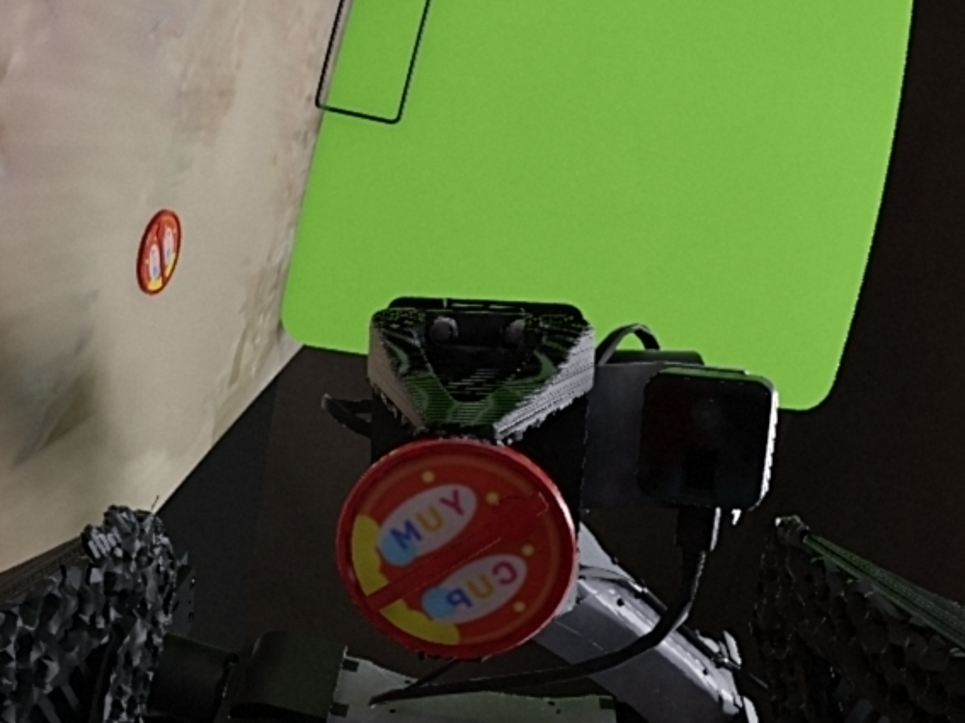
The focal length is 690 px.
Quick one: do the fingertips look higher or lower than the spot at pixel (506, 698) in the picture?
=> The fingertips are higher in the picture.
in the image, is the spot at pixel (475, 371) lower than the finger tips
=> No.
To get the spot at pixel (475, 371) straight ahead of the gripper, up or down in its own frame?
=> For pointing at the spot at pixel (475, 371), the required vertical shift in gripper coordinates is down.
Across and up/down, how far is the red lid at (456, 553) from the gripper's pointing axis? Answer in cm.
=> Aligning the claw with the red lid at (456, 553) in the gripper frame takes 0.2 cm left and 2.7 cm down.
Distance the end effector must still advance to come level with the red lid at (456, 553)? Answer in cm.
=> Measured along the approach axis, the fingertips are short of the red lid at (456, 553) by 3.1 cm.
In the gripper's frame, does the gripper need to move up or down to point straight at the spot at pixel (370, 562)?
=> In the tool frame, the vertical direction toward the spot at pixel (370, 562) is down.
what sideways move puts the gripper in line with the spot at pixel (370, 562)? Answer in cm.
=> I need to move sideways to line up with the spot at pixel (370, 562), and the move is 2.0 cm left.
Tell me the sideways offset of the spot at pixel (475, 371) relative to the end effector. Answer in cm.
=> The TCP must translate sideways to align with the spot at pixel (475, 371), by 0.3 cm right.
